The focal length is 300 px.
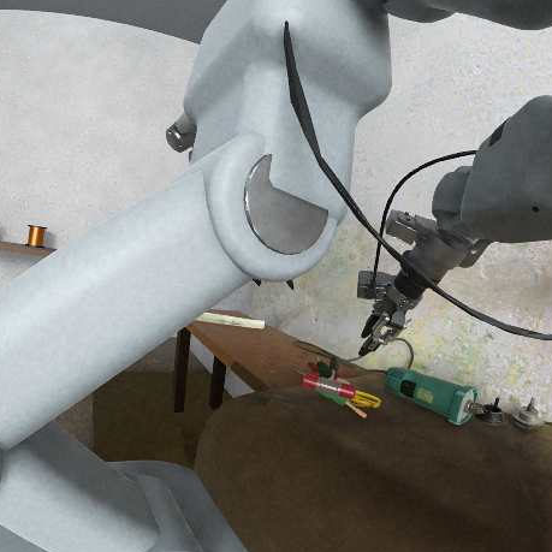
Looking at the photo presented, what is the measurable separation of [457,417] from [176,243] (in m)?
0.54

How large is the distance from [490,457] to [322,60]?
22.83 inches

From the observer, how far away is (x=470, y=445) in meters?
0.37

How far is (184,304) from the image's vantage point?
243 millimetres

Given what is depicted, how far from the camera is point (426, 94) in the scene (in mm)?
727

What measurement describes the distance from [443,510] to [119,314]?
392 millimetres

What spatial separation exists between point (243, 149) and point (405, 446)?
0.46 meters

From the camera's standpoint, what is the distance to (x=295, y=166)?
0.878 feet

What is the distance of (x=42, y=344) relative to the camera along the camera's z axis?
0.17 meters

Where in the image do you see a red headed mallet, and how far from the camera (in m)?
(320, 386), 0.508 m

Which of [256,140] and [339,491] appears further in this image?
[339,491]

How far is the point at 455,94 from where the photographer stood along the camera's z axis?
25.28 inches

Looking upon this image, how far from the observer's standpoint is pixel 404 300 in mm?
405

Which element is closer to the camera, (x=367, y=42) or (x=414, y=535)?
(x=414, y=535)

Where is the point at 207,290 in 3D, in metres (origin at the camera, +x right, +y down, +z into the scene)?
(-0.059, 0.013, 0.254)

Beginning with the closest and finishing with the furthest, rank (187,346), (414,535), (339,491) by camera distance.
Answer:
(414,535) → (339,491) → (187,346)

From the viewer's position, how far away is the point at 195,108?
14.60 inches

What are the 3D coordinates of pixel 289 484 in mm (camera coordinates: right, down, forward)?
(20, 266, 320)
